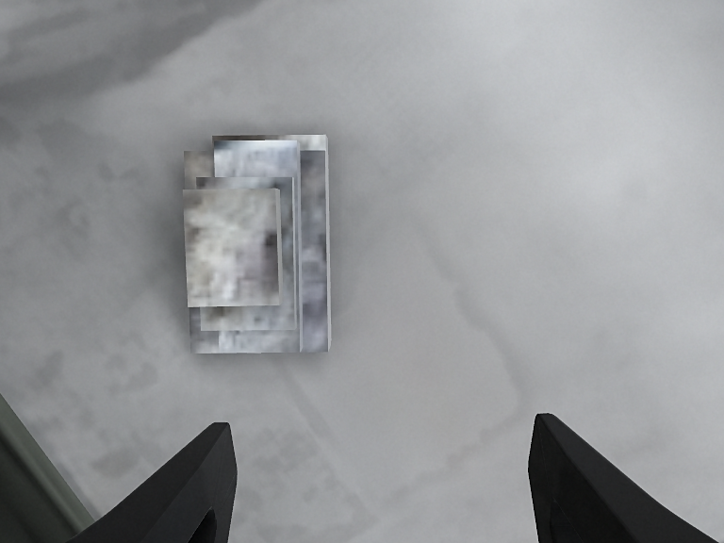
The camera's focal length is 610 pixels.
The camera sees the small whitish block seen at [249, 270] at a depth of 20 cm.
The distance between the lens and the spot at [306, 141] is 23 cm.
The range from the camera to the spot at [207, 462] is 10 cm.
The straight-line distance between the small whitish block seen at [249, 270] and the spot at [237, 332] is 3 cm.
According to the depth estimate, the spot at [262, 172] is 21 cm from the camera.
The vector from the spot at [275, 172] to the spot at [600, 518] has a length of 16 cm.
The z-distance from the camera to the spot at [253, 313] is 21 cm.
